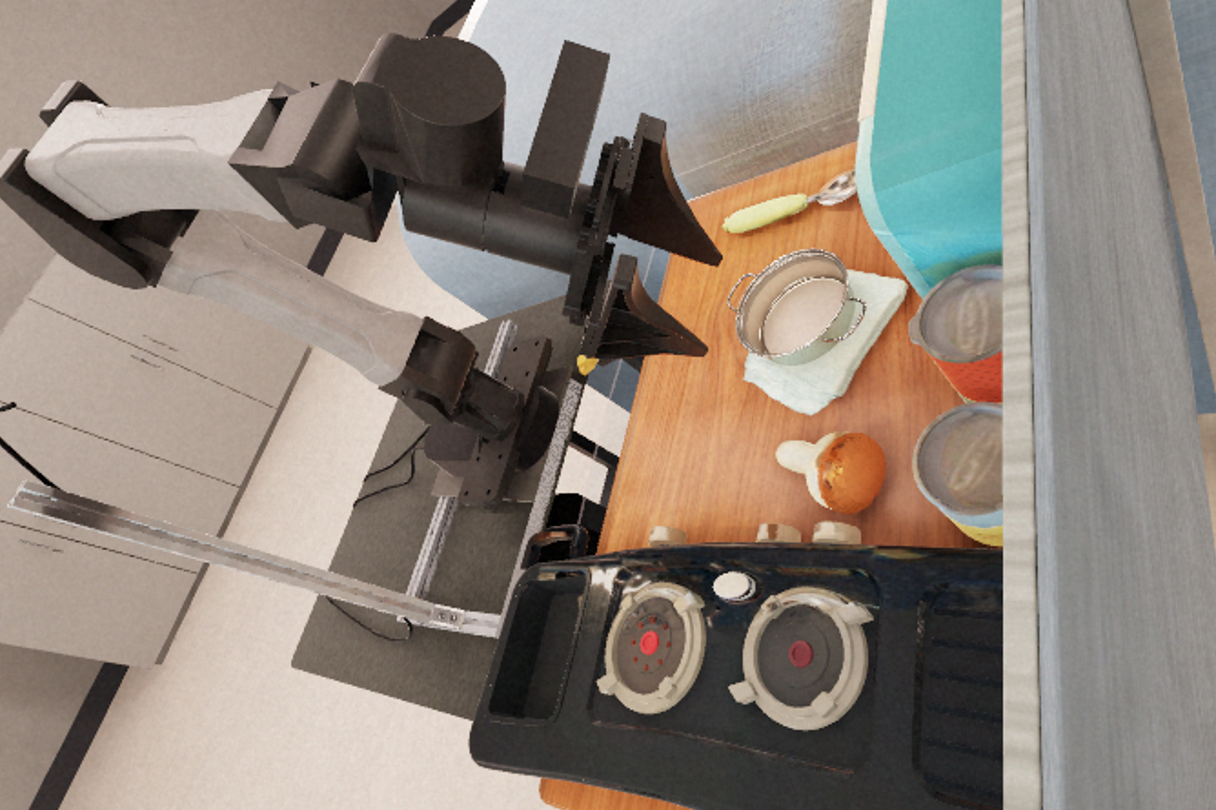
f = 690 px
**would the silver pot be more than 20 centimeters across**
no

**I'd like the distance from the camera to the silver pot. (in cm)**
56.2

